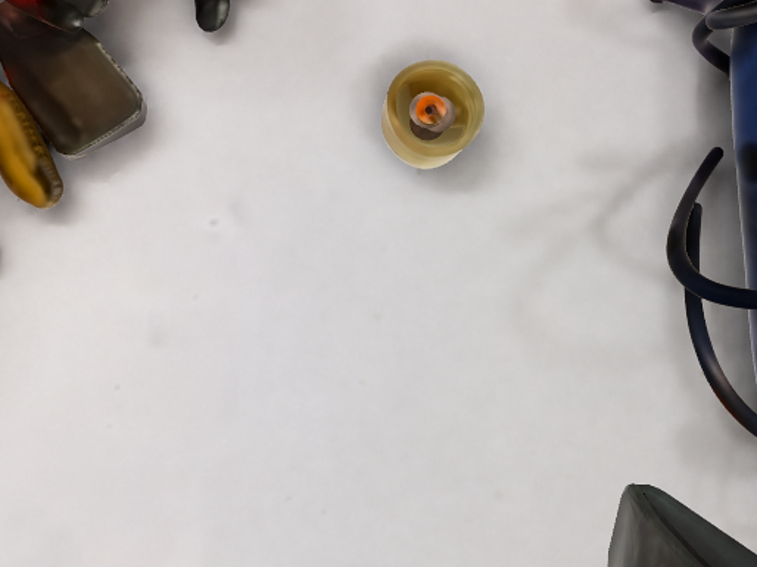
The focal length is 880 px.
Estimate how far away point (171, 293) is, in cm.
28.1
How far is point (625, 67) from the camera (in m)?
0.294
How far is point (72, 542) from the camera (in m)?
0.272
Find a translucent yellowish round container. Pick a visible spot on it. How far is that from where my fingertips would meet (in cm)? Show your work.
Where the fingertips would meet: pixel (288, 537), depth ~ 9.6 cm
Translucent yellowish round container: pixel (466, 94), depth ~ 27.7 cm
Forward = object depth - fingertip depth = 27.7 - 9.6 = 18.1 cm
Right of the fingertips ~ 5.0 cm
Down from the fingertips ~ -7.2 cm
Straight-line distance = sqrt(forward**2 + right**2 + down**2) = sqrt(18.1**2 + 5.0**2 + (-7.2)**2) = 20.1 cm
